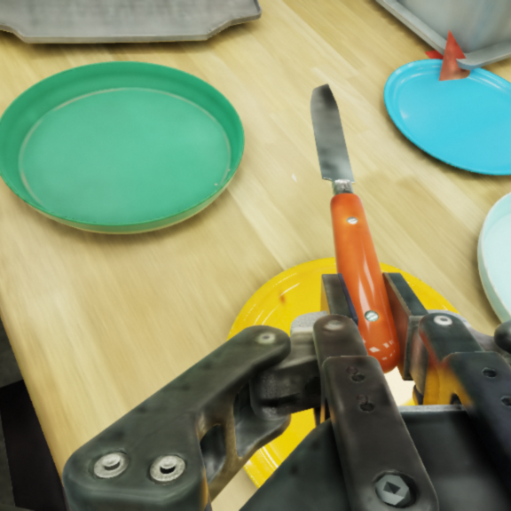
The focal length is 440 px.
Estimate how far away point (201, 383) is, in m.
0.093
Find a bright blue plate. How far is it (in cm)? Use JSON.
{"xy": [425, 109], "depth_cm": 45.4}
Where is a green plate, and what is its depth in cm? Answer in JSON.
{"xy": [165, 137], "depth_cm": 37.6}
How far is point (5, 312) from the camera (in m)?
0.275
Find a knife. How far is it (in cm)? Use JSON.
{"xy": [348, 257], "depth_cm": 16.3}
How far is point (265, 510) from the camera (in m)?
0.067
